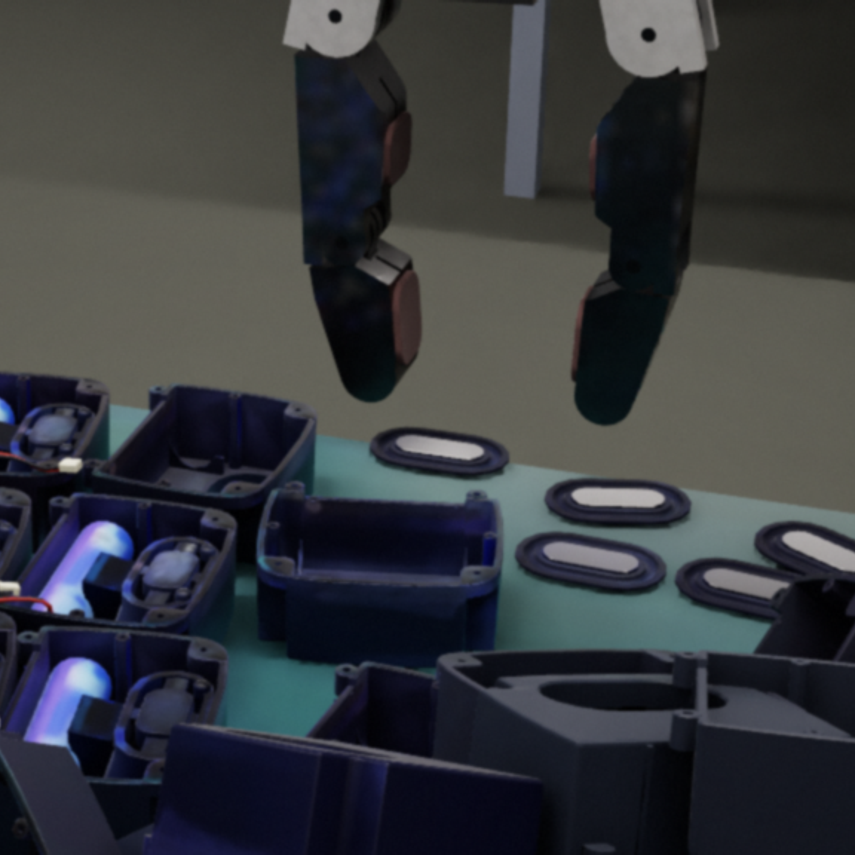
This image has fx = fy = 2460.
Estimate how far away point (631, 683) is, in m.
0.594
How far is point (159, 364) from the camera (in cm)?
269.0
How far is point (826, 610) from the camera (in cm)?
66.7
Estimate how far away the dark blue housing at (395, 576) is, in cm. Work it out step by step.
Actual size ~ 7.5 cm
Edges: (257, 570), (500, 581)
Size in pixels = sqrt((500 - 257)**2 + (581 - 570)**2) = 243 px
Depth = focal length * actual size / size in pixels = 2460 * 7.5 / 243 = 75.9 cm
